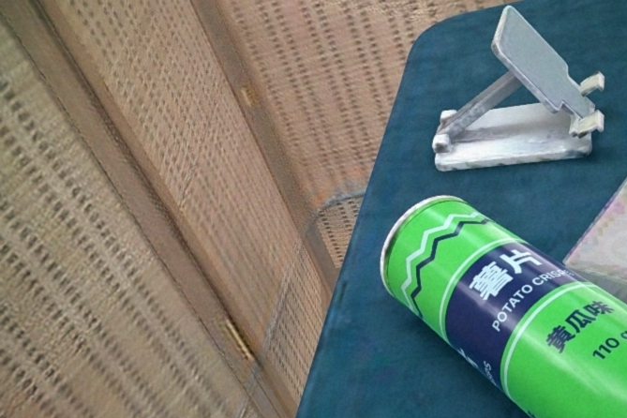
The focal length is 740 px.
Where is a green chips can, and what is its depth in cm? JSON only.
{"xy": [481, 311], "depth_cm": 34.1}
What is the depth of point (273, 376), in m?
1.012
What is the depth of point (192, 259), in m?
0.861
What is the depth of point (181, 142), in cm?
94.4
